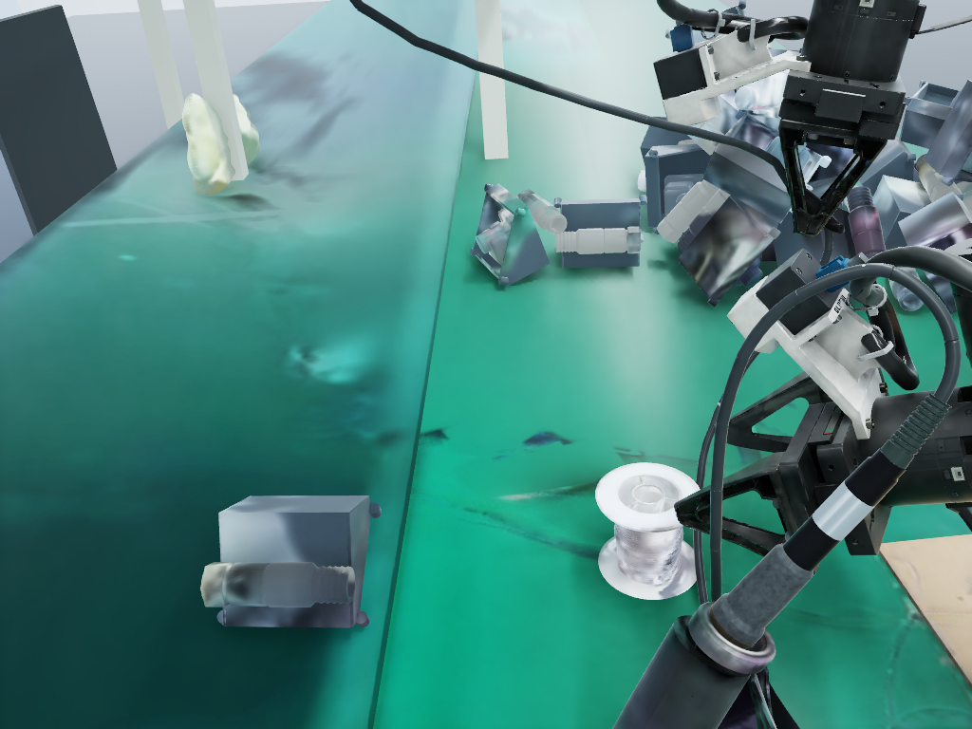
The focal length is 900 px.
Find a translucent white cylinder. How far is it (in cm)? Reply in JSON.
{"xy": [605, 244], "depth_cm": 95.3}
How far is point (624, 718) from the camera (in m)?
0.412
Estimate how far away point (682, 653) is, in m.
0.388
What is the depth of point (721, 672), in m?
0.381
